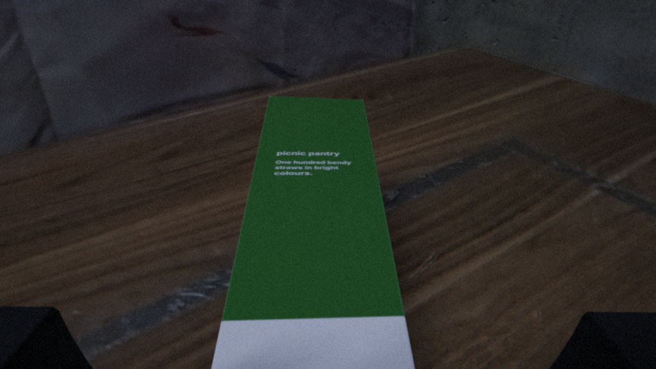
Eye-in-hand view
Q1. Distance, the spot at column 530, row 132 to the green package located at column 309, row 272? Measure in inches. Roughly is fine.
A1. 15 inches.

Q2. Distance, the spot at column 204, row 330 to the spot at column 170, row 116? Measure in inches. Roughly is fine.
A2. 12 inches.

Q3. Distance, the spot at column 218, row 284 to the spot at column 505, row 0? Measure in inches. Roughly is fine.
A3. 24 inches.

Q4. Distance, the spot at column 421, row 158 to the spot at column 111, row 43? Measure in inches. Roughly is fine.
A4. 12 inches.

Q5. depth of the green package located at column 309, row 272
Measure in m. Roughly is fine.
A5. 0.15 metres.

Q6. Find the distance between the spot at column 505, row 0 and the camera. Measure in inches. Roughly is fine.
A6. 26 inches.

